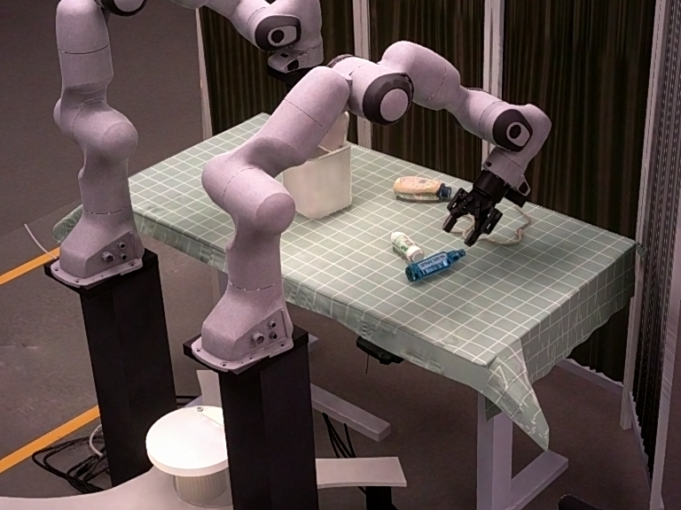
Tell me the distance from the viewpoint to the beige bottle at pixel (x=408, y=192). Use m. Number only.
3.3
Say how far the beige bottle at pixel (x=408, y=192) is from the blue bottle at pixel (x=430, y=268). Use m. Number only.
0.4
Estimate how far the spot at (x=361, y=184) lies from the spot at (x=262, y=444) in the physical scene. Use m. Number only.
0.8
What's the depth of the spot at (x=301, y=100) in this frame, in m? Number only.
2.6
Camera-to-blue bottle at pixel (x=430, y=268) range, in m? Number only.
3.0
what is distance between the spot at (x=215, y=179) and the spot at (x=394, y=207)
Use m. Number only.
0.8
